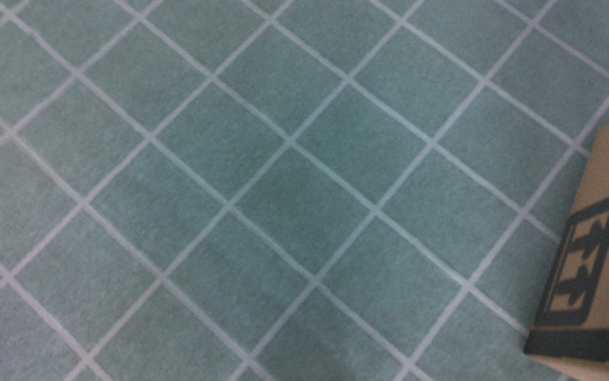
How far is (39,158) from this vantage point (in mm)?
207

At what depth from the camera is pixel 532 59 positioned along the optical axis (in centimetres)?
21.9

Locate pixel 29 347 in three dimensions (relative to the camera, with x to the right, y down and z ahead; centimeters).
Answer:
(-10.5, 6.0, 18.6)

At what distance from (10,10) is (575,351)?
26.8 centimetres

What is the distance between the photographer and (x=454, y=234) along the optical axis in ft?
0.649

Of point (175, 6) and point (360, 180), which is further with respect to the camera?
point (175, 6)

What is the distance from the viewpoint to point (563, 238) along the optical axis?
192 millimetres

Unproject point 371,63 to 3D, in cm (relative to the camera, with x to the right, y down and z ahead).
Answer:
(3.0, -5.7, 21.9)

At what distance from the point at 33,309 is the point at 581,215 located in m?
0.214

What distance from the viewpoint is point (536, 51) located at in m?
0.220

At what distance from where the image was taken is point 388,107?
0.700 feet

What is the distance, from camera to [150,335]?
0.187m

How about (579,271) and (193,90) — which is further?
(193,90)

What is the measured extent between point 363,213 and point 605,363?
9.7 cm

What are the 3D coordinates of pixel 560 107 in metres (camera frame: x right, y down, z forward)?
(0.112, -0.036, 0.213)

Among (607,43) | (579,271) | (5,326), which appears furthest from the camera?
(607,43)

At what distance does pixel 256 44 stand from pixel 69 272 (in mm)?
126

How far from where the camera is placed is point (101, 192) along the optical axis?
0.664 feet

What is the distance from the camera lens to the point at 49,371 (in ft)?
0.603

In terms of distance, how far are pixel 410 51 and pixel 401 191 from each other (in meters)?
0.066

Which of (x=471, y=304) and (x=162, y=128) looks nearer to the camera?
(x=471, y=304)

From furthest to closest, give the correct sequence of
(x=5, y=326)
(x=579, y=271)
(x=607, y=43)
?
(x=607, y=43) > (x=5, y=326) > (x=579, y=271)

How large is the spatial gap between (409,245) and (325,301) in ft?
0.133
